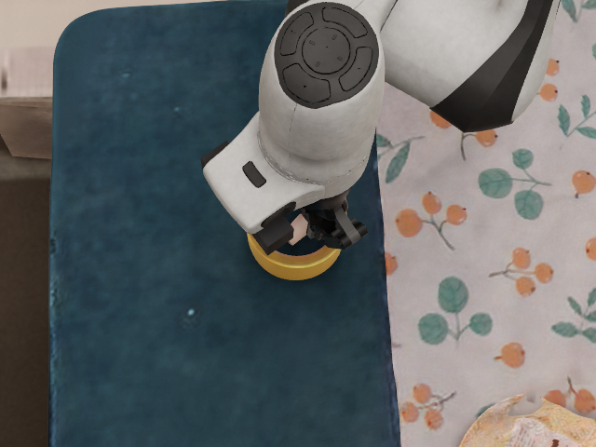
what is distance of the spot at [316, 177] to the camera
0.91 m
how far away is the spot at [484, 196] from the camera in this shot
1.24 m
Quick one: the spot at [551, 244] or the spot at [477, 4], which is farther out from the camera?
the spot at [551, 244]
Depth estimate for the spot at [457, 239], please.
1.22 m
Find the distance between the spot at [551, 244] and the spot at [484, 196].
0.08 m
